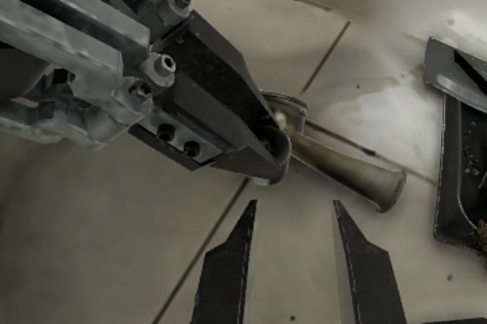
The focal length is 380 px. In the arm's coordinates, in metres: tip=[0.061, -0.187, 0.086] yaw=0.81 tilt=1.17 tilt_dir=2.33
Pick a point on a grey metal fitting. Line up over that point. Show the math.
Grey metal fitting: pixel (390, 182)
Going straight down, the gripper lands at: (269, 284)
Offset right in the picture ≈ 0.076 m
Offset up in the picture ≈ 0.061 m
Picture right, in the arm's axes = (cos(yaw), sin(yaw)) = (cos(0.81), sin(0.81)) = (0.689, 0.724)
Picture up, in the arm's axes = (-sin(yaw), cos(yaw)) = (-0.724, 0.689)
Move = offset right × picture right + offset up × picture up = 0.076 × (0.689, 0.724) + 0.061 × (-0.724, 0.689) = (0.008, 0.097) m
Goal = tip + move = (0.061, -0.187) + (0.008, 0.097) = (0.069, -0.090) m
Distance to move = √(0.008² + 0.097²) = 0.097 m
Lined up before the move (within 0.02 m)? 0.097 ≥ 0.02, so no
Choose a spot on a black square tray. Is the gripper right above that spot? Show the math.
Black square tray: pixel (463, 200)
Going straight down, the gripper lands at: (269, 284)
Offset right in the picture ≈ 0.150 m
Offset up in the picture ≈ 0.066 m
Picture right, in the arm's axes = (cos(yaw), sin(yaw)) = (cos(0.81), sin(0.81)) = (0.689, 0.724)
Picture up, in the arm's axes = (-sin(yaw), cos(yaw)) = (-0.724, 0.689)
Move = offset right × picture right + offset up × picture up = 0.150 × (0.689, 0.724) + 0.066 × (-0.724, 0.689) = (0.056, 0.154) m
Goal = tip + move = (0.061, -0.187) + (0.056, 0.154) = (0.117, -0.033) m
Distance to move = √(0.056² + 0.154²) = 0.164 m
Lined up (within 0.02 m)? 0.164 ≥ 0.02, so no
